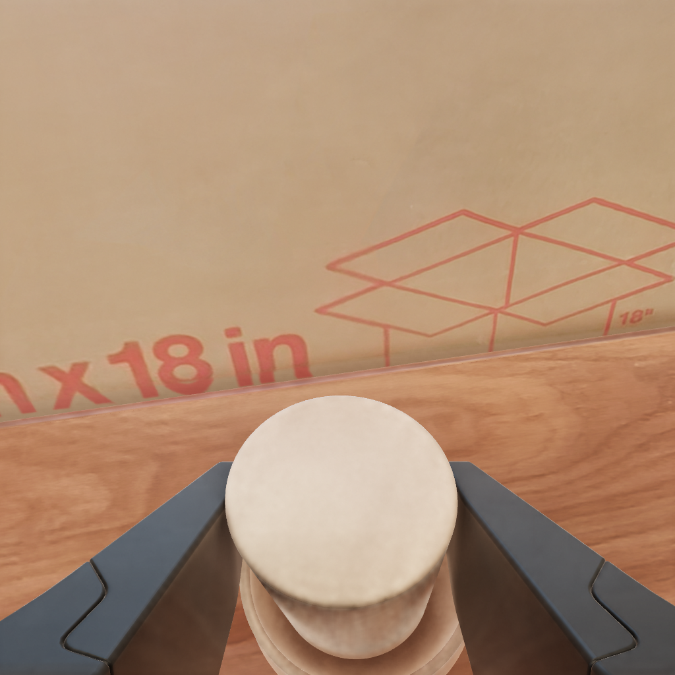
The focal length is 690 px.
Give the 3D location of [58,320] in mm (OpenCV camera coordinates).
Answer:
(-111, -7, 274)

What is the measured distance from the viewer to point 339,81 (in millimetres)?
218

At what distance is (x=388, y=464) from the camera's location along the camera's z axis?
0.095m

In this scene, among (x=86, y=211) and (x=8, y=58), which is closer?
(x=8, y=58)

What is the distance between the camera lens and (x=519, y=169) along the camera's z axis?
24.8 cm

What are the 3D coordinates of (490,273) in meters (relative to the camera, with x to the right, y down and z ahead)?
(0.063, -0.026, 0.281)

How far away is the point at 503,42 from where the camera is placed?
215mm

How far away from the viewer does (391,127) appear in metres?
0.231

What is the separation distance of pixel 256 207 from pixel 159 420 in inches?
3.89

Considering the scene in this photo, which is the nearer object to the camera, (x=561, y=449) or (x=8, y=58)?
(x=8, y=58)

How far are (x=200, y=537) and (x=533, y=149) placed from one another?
20.3cm

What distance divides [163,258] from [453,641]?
7.14 inches

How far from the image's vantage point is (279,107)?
222 mm

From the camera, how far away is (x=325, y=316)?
0.943ft

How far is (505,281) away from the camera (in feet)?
0.932

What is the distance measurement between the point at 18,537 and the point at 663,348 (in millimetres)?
269

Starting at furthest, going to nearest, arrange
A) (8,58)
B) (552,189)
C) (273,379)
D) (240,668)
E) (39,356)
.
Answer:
(273,379) → (39,356) → (552,189) → (240,668) → (8,58)
